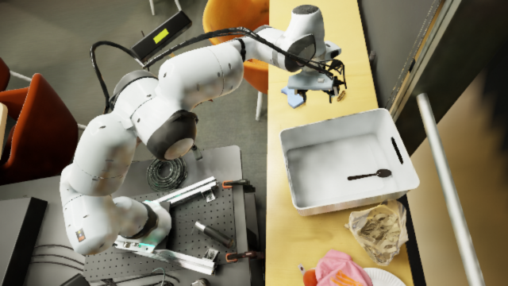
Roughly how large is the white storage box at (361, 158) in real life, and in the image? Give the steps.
Physical size ≈ 40.9 cm
Endpoints: (286, 175), (406, 149)
Apparent size = √((406 − 286)² + (175 − 149)²) = 123 px
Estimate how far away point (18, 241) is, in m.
1.04
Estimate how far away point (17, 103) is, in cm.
179.1
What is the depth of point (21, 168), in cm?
148.4
